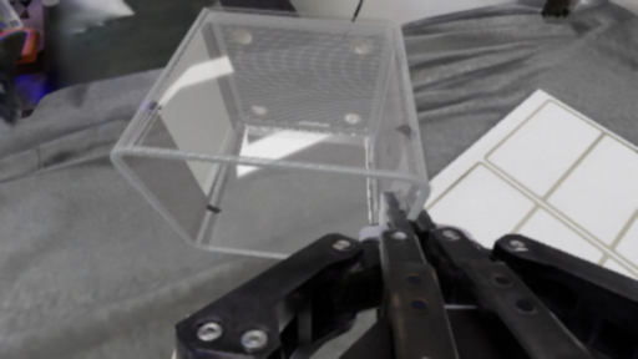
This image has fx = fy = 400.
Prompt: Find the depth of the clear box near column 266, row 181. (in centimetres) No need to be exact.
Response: 22

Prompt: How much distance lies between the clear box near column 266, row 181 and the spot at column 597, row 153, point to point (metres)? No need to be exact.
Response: 0.27

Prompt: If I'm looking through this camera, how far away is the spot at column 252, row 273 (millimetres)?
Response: 241

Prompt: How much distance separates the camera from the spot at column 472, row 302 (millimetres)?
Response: 94

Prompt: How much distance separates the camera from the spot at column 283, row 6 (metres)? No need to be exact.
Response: 1.62

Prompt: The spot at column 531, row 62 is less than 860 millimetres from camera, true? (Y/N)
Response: Y

